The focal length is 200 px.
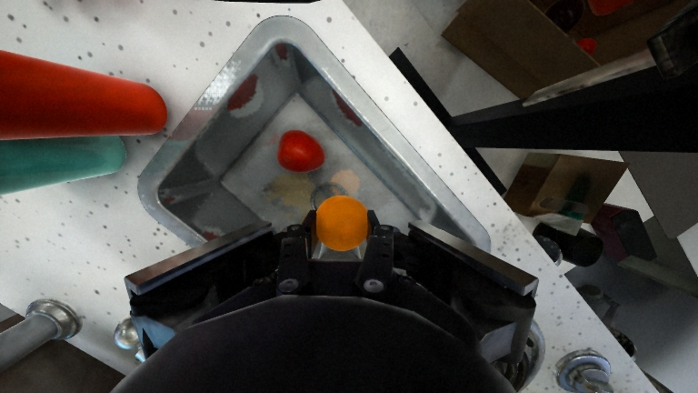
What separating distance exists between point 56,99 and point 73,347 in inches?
10.28

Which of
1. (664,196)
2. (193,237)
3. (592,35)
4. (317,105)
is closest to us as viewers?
(193,237)

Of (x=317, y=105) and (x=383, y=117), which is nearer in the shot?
(x=383, y=117)

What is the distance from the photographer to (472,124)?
18.18 inches

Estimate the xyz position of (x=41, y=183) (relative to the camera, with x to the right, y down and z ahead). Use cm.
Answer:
(-17.2, -0.7, 11.4)

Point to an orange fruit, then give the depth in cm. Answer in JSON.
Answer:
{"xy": [348, 213], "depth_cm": 13.7}

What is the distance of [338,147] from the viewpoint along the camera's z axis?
0.712 feet

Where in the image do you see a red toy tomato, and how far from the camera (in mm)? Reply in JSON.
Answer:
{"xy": [294, 148], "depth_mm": 181}

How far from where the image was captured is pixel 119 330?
13.1 centimetres

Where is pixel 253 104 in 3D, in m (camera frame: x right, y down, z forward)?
(-0.079, -0.076, 0.168)

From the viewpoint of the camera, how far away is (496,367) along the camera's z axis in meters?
0.19

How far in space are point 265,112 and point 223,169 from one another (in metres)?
0.08

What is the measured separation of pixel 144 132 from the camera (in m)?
0.14

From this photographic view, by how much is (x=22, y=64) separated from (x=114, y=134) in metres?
0.04

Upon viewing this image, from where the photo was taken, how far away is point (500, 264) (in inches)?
2.91

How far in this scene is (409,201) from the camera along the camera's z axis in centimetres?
21.6

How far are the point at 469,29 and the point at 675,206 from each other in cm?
105.2

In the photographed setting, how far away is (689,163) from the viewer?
0.72m

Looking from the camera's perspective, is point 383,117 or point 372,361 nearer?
point 372,361
